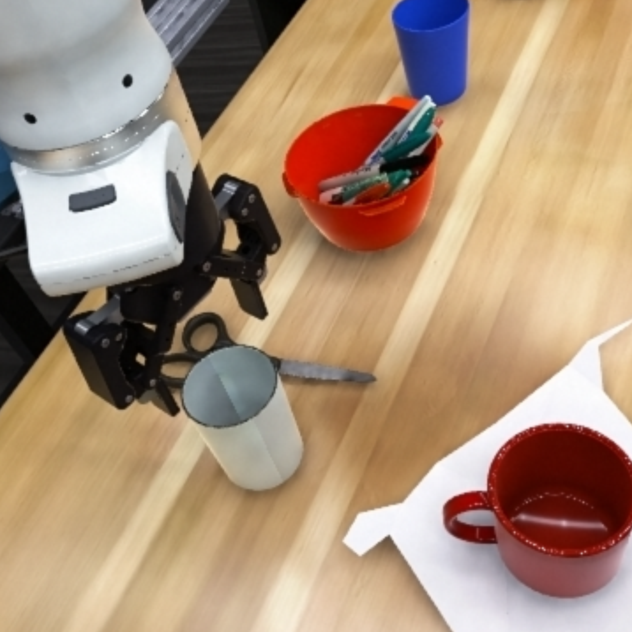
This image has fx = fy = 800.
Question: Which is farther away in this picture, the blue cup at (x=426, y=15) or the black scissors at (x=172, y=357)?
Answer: The blue cup

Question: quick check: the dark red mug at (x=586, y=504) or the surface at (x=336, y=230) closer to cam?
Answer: The dark red mug at (x=586, y=504)

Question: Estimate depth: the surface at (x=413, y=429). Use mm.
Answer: 620 mm

